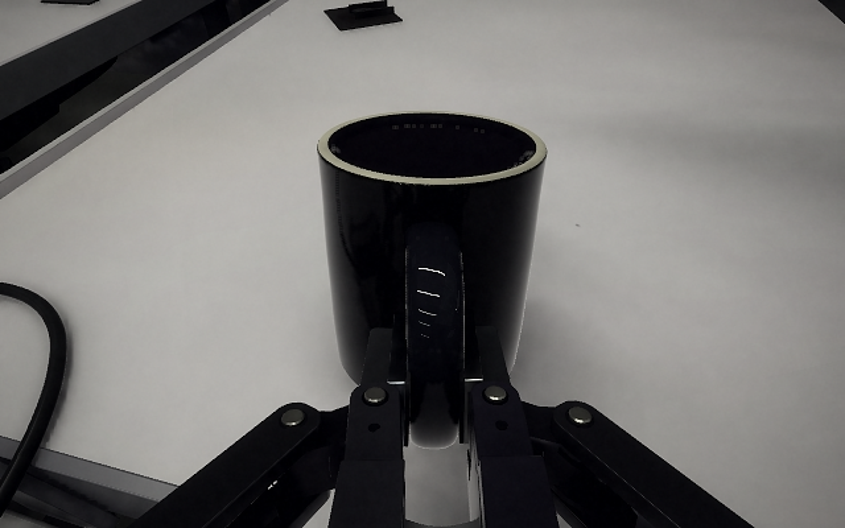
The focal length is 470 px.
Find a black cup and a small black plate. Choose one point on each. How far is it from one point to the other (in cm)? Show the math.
Black cup: at (456, 182), depth ≈ 13.6 cm
Small black plate: at (387, 15), depth ≈ 57.2 cm
Difference in the image plane ≈ 28.3 cm
Depth difference = 57.2 − 13.6 = 43.6 cm
Distance = √(difference in the image plane² + depth difference²) = √(28.3² + 43.6²) = 52.0 cm
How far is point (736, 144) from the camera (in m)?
0.36
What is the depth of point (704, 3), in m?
0.61
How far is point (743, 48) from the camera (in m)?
0.50
